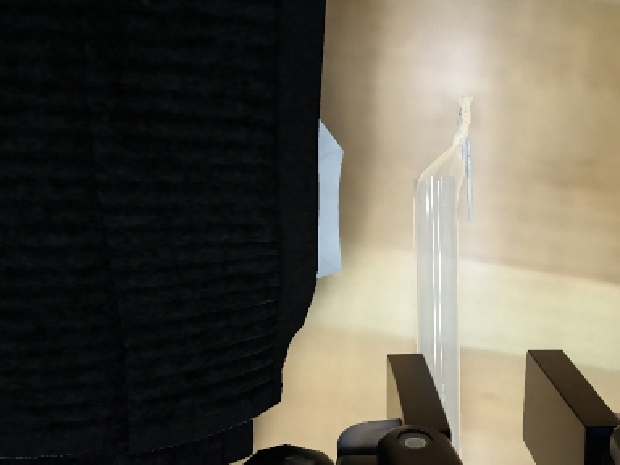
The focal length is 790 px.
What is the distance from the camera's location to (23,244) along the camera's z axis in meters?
0.20

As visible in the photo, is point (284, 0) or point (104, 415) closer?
point (284, 0)

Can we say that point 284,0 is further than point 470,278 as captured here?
No

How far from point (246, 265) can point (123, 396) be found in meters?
0.05

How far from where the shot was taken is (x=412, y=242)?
0.23 metres

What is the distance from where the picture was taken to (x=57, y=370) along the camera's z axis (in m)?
0.21

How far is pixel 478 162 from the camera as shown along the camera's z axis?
0.745 ft

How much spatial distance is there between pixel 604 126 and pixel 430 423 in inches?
5.01

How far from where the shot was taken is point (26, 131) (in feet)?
0.63

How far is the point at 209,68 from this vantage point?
0.602 feet

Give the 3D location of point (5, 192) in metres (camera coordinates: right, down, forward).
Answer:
(-0.074, -0.010, 0.193)

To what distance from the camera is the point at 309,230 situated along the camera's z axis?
20.9 centimetres

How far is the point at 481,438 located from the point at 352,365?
4.7 centimetres

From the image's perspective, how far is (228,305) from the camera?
0.22 m

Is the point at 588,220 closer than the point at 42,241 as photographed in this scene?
No

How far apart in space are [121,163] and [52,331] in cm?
5.1

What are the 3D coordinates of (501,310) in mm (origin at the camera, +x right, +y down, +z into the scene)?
(58, 24, 236)
